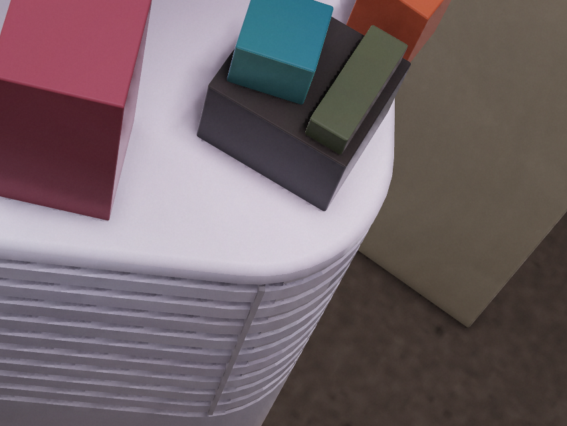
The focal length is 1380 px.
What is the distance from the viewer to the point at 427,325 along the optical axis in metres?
1.19

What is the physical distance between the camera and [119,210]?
528mm

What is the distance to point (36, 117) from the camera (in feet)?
1.51

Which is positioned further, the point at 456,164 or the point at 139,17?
the point at 456,164

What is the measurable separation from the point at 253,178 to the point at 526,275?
0.72 m

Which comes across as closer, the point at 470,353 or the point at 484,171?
the point at 484,171

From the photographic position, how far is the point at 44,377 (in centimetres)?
65.4

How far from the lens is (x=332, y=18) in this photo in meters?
0.53

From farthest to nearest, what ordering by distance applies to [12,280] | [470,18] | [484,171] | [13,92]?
[484,171]
[470,18]
[12,280]
[13,92]

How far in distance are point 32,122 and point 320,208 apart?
0.13 metres

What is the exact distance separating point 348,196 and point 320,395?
2.026ft

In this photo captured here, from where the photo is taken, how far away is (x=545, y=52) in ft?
2.82

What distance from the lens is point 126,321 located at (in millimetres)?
579

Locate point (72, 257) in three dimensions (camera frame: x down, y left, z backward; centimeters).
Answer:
(1.7, 8.0, -52.0)

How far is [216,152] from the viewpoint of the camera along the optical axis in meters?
0.55

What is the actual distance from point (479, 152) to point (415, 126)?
0.05m

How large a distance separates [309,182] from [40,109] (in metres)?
0.12

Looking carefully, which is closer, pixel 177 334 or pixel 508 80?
pixel 177 334

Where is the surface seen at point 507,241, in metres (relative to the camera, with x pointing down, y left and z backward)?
(0.022, -0.171, -1.049)

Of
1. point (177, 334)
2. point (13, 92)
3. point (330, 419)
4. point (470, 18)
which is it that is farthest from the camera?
point (330, 419)

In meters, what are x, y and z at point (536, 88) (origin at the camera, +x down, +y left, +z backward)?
(-0.080, -0.164, -0.892)

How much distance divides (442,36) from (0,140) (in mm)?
484

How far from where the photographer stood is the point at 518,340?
1.20 metres
